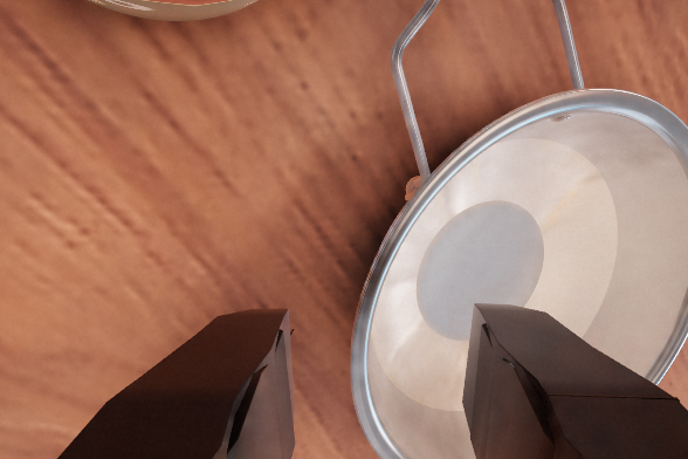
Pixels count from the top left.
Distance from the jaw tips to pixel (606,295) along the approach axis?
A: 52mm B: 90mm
A
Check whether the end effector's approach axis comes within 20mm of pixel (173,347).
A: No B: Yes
A
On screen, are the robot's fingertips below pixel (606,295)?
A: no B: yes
B
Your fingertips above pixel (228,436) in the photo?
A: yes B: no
A
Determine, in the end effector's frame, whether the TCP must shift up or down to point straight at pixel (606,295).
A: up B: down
B
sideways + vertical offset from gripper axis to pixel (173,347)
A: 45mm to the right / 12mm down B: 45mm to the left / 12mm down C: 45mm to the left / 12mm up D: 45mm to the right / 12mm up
B
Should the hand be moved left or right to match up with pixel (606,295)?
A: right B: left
A
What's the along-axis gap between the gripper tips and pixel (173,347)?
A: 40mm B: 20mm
B
